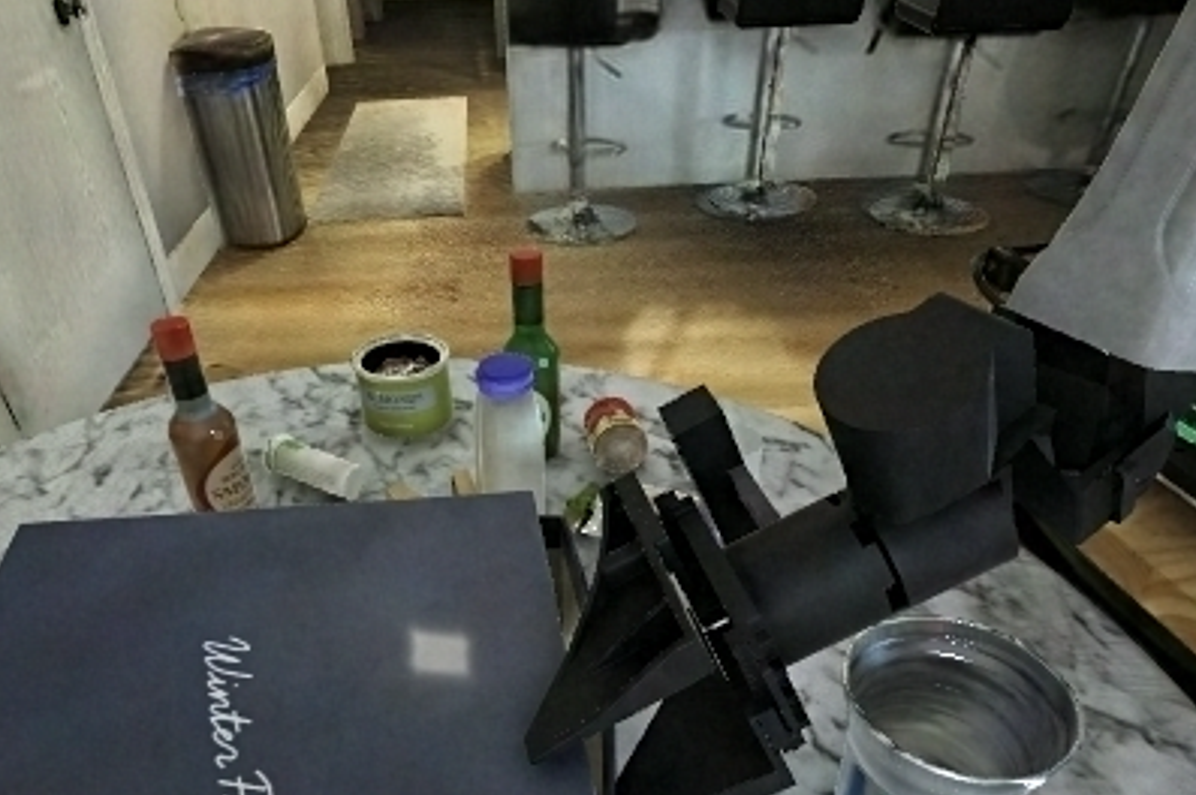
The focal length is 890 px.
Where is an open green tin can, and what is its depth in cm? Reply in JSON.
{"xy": [393, 380], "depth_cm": 75.8}
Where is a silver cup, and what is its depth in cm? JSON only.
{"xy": [938, 751], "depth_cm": 46.5}
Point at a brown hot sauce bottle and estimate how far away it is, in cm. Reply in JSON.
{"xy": [200, 465], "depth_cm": 64.0}
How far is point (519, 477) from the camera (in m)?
0.64
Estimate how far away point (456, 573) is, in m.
0.43
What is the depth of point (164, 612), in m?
0.41
